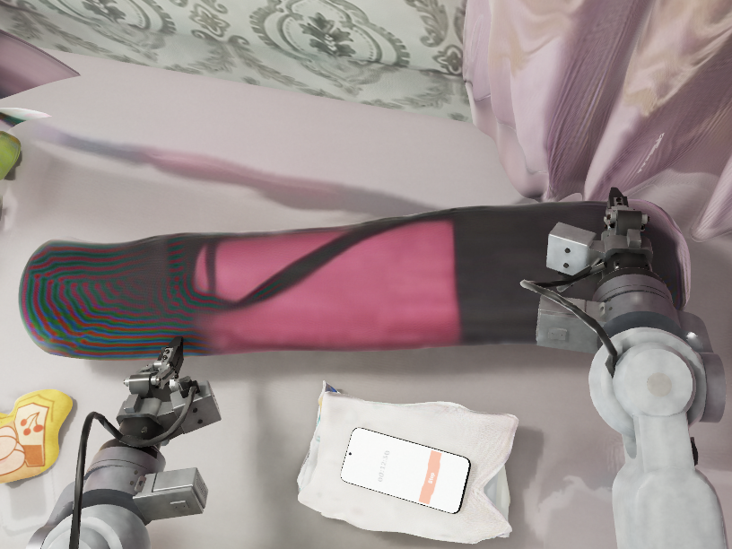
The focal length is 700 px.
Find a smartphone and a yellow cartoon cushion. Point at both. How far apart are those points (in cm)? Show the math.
Smartphone: pixel (428, 481), depth ≈ 88.0 cm
Yellow cartoon cushion: pixel (38, 414), depth ≈ 100.3 cm
Difference in the image plane ≈ 55.9 cm
Depth difference = 100.3 − 88.0 = 12.3 cm
Distance = √(difference in the image plane² + depth difference²) = √(55.9² + 12.3²) = 57.2 cm
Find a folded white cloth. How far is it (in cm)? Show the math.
Pixel: (475, 439)
Edges: (318, 453), (492, 477)
Apparent span = √((492 − 318)² + (477 − 453)²) = 176 px
Actual span ≈ 22.8 cm
Depth = focal length × actual span / apparent span = 700 × 22.8 / 176 = 90.7 cm
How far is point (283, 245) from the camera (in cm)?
90.6
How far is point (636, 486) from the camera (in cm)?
53.8
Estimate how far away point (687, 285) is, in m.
0.857
